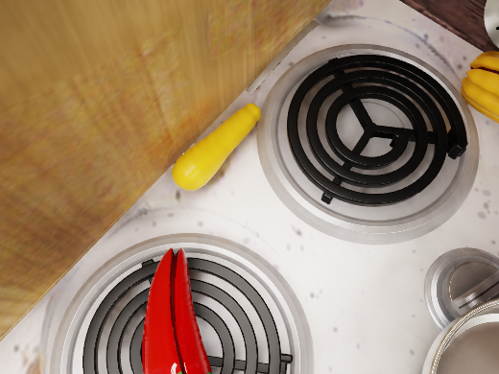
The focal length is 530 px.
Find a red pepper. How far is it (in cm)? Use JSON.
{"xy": [166, 348], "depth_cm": 24.0}
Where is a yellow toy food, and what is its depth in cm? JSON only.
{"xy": [225, 141], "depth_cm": 31.5}
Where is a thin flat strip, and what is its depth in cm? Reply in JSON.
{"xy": [253, 84], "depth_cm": 34.7}
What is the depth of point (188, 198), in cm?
31.9
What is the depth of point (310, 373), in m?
0.276
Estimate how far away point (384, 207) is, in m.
0.313
